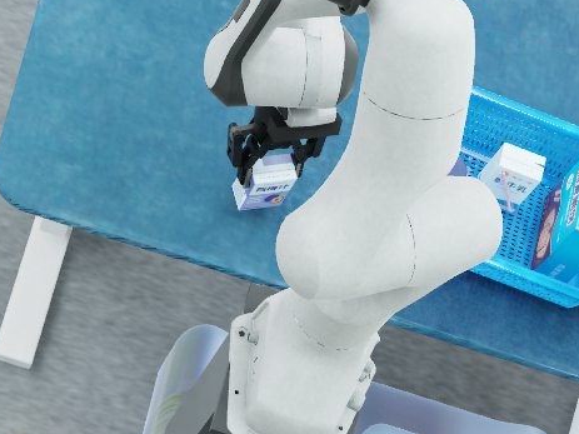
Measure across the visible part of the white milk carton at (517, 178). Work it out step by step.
Physical size ≈ 7.3 cm
Edges: (492, 157), (532, 191)
Size in the image = √((532 − 492)² + (191 − 157)²) = 52 px
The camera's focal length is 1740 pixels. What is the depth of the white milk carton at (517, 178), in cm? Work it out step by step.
Depth = focal length × physical size / size in the image = 1740 × 7.3 / 52 = 244.3 cm
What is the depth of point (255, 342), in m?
2.107
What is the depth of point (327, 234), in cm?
179.4
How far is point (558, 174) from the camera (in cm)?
254.5
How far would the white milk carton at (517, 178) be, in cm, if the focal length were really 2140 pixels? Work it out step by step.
Depth = focal length × physical size / size in the image = 2140 × 7.3 / 52 = 300.4 cm
